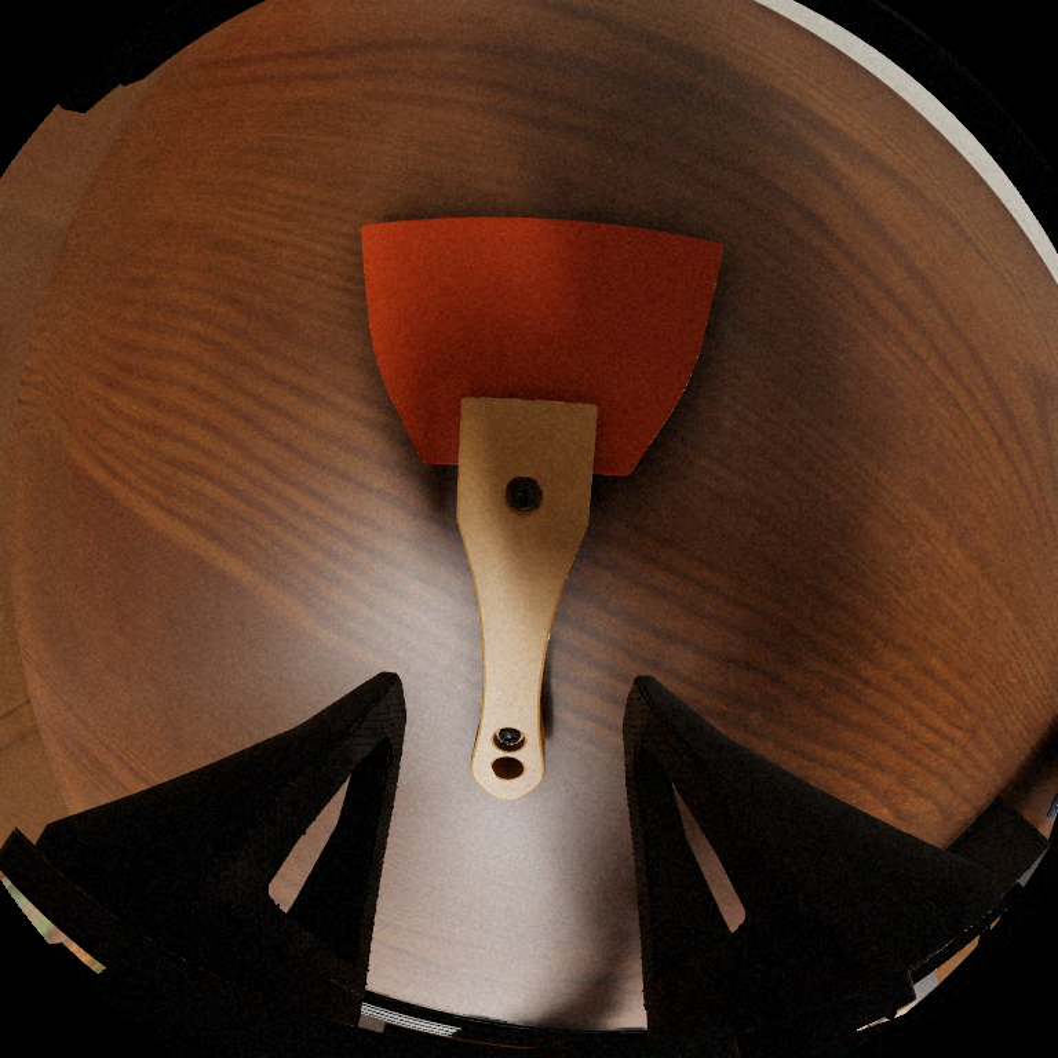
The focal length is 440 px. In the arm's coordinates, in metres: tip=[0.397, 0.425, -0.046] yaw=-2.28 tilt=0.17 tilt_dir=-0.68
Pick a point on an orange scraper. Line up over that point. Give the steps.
Orange scraper: pixel (499, 383)
Spot straight below the gripper: (520, 647)
Gap right in the picture ≈ -0.009 m
Gap up in the picture ≈ 0.071 m
Picture right, in the arm's axes = (cos(yaw), sin(yaw)) = (cos(-2.28), sin(-2.28)) = (-0.651, -0.759)
Picture up, in the arm's axes = (-sin(yaw), cos(yaw)) = (0.759, -0.651)
Move = gap right × picture right + gap up × picture up = -0.009 × (-0.651, -0.759) + 0.071 × (0.759, -0.651) = (0.060, -0.039) m
Goal = tip + move = (0.397, 0.425) + (0.060, -0.039) = (0.457, 0.386) m
Length of the move = √(0.060² + (-0.039)²) = 0.072 m
Lined up to begin with (within 0.02 m)? 0.072 ≥ 0.02, so no
